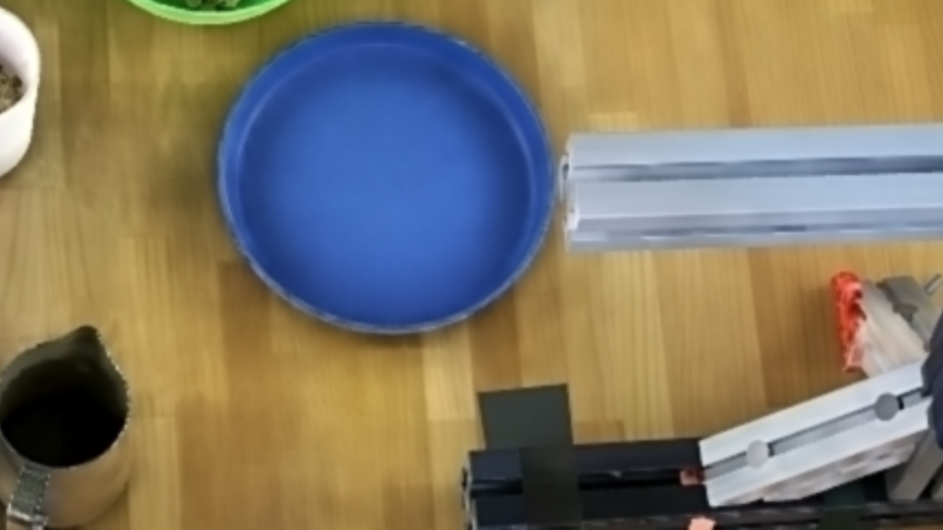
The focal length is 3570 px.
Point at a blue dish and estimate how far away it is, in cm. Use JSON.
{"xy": [353, 213], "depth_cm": 196.2}
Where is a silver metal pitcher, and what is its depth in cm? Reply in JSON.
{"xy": [86, 445], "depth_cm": 187.9}
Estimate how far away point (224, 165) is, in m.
1.948
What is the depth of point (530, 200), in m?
1.981
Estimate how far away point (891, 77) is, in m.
2.057
